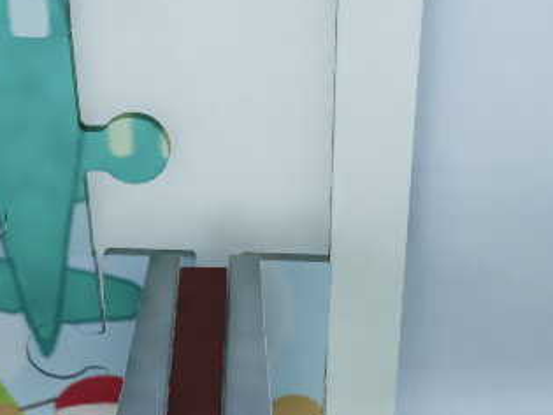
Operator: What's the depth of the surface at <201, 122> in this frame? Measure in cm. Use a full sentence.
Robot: The distance from the camera to the surface at <201, 122> is 12.0cm.
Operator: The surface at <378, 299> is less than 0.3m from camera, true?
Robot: yes
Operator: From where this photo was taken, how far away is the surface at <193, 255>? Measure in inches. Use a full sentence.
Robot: From the lens, the surface at <193, 255> is about 5.0in away.
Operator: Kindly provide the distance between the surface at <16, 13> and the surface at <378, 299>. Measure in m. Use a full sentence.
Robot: From the surface at <16, 13> to the surface at <378, 299> it is 0.055m.
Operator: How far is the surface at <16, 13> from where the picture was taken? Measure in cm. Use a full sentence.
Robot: Along the camera's viewing axis, the surface at <16, 13> is 11.2cm out.
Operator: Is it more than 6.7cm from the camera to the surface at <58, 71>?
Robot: yes
